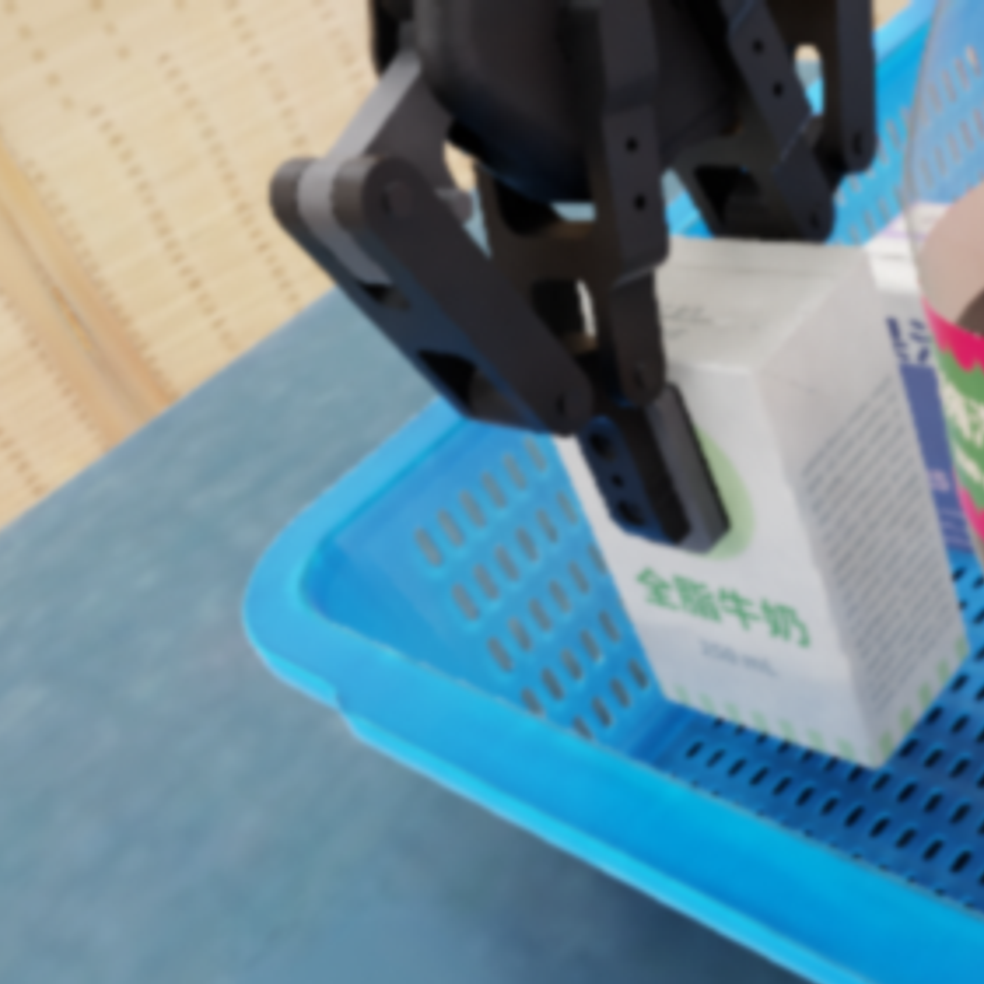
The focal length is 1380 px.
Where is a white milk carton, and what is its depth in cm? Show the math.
Position in the image: (870, 576)
Endpoints: (681, 235), (819, 752)
Size in pixels = sqrt((819 - 681)**2 + (752 - 235)**2) = 535 px
True size ~ 11.6 cm
Depth = focal length * true size / size in pixels = 1380 * 11.6 / 535 = 29.9 cm
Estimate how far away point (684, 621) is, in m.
0.312
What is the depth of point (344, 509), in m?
0.317
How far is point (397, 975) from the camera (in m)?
0.352
